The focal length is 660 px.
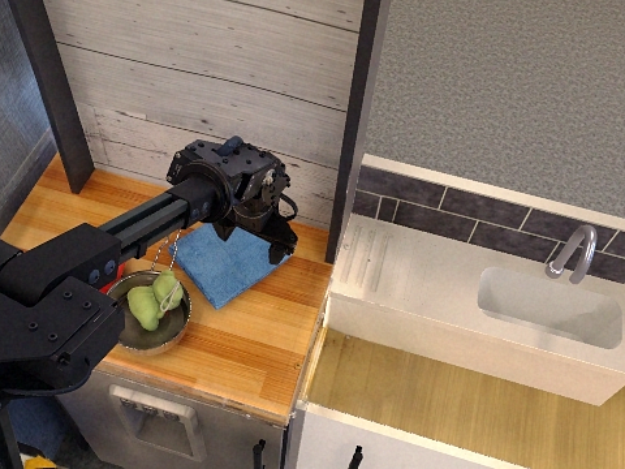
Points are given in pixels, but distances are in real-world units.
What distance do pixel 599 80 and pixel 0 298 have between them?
6.409 ft

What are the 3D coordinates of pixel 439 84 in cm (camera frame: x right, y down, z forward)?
(36.2, -43.0, 187.9)

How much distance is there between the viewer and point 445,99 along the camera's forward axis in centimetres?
184.4

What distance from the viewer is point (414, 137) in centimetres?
175.4

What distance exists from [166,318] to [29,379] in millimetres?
415

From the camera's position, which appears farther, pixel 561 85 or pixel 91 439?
pixel 561 85

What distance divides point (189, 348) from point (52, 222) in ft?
0.812

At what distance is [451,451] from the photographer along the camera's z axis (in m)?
0.798

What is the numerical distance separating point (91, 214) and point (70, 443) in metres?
0.626

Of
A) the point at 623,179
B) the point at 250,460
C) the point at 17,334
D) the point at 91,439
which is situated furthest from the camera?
the point at 623,179

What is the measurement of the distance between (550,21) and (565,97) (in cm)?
34.0

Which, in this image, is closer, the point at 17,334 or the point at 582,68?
the point at 17,334

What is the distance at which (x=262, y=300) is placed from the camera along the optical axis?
0.765m

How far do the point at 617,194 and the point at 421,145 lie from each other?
1.681 ft

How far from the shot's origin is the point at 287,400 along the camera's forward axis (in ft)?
2.291

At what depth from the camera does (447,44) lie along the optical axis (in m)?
1.979

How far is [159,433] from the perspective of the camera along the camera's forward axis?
961 mm

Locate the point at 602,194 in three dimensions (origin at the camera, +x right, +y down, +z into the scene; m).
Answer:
(0.738, -0.101, 1.683)

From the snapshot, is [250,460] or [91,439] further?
[91,439]

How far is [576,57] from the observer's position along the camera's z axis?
1.983 m

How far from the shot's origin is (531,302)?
33.50 inches

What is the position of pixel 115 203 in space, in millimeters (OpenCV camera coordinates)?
(-251, -39, 829)

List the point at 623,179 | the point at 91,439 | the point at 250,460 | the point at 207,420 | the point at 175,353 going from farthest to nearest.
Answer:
the point at 623,179
the point at 91,439
the point at 250,460
the point at 207,420
the point at 175,353
